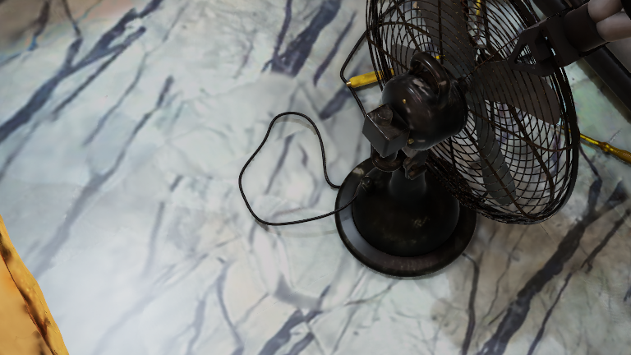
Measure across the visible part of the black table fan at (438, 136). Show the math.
True size ≈ 30.8 cm
Edges: (363, 125), (578, 159)
Apparent size = √((578 − 363)² + (159 − 125)²) = 218 px
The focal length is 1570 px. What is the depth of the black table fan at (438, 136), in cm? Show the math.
Distance = focal length × true size / apparent size = 1570 × 30.8 / 218 = 221.8 cm
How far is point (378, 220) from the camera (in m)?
2.49
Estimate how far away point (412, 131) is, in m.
2.23
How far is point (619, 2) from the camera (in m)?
1.99
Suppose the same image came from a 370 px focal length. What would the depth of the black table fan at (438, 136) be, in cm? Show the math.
Distance = focal length × true size / apparent size = 370 × 30.8 / 218 = 52.3 cm
